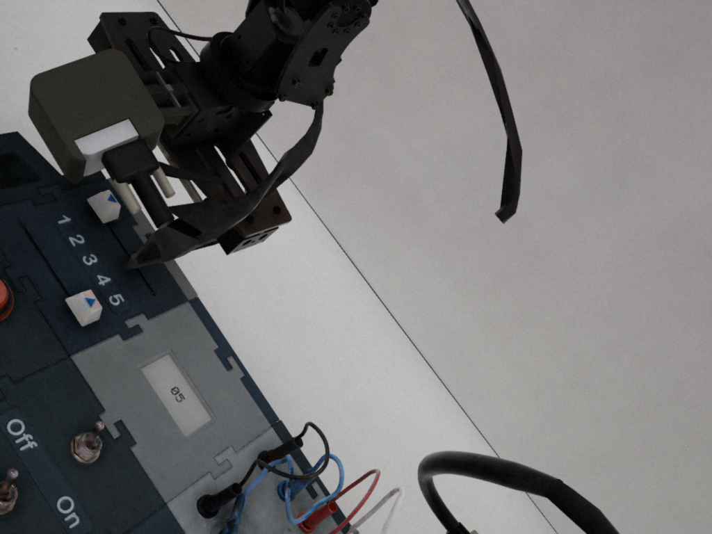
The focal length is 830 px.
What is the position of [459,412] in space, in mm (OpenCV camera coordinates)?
(104, 147, 836)

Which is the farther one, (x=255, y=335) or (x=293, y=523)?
(x=255, y=335)

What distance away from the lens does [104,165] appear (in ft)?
1.237

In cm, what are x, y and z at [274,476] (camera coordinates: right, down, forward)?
(-5.2, 13.3, 52.4)

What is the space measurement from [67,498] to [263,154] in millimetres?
475

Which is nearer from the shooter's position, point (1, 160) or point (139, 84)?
point (139, 84)

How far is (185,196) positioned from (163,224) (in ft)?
1.187

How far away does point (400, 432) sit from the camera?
76.0cm

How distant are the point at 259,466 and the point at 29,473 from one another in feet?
0.481

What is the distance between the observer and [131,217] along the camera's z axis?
0.555 m

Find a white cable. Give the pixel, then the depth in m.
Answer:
[386,526], 0.440 m

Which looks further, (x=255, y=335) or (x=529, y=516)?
(x=529, y=516)

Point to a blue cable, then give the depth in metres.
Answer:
(302, 519), 0.489 metres

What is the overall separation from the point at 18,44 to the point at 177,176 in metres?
0.377

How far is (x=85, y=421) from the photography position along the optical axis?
45.5 centimetres

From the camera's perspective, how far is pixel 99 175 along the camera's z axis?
1.819ft

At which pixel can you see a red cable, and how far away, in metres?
(377, 476), 0.467 metres

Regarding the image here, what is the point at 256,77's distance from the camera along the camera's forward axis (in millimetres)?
431

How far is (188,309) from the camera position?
0.547 meters

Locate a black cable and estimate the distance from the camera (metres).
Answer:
(322, 437), 0.466 metres

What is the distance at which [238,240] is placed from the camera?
456 millimetres
